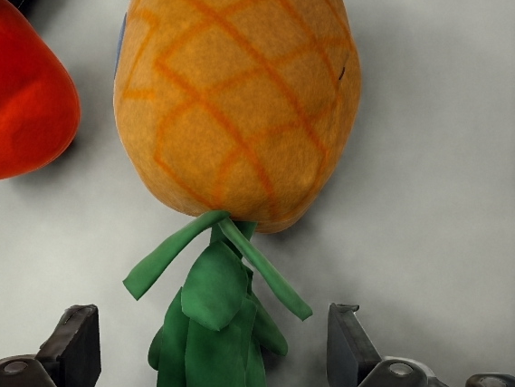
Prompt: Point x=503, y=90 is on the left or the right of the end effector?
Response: right

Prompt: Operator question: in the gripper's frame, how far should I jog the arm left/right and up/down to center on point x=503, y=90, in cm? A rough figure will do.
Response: right by 10, up by 8

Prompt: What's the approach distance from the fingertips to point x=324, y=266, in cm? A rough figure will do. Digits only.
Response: 2

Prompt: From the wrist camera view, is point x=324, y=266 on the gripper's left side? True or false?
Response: False

